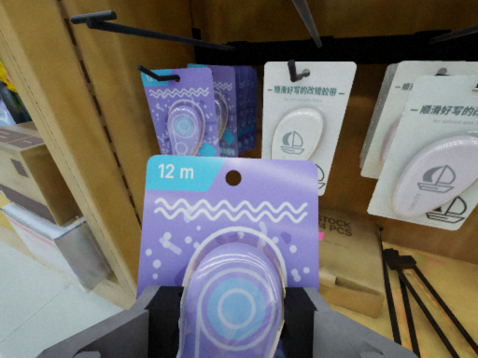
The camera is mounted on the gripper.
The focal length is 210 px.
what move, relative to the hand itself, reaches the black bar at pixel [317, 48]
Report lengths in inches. About 4.5 in right, 8.8 in up and 7.6 in forward.
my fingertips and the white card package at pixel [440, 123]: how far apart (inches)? I'd put it at 7.5 in.
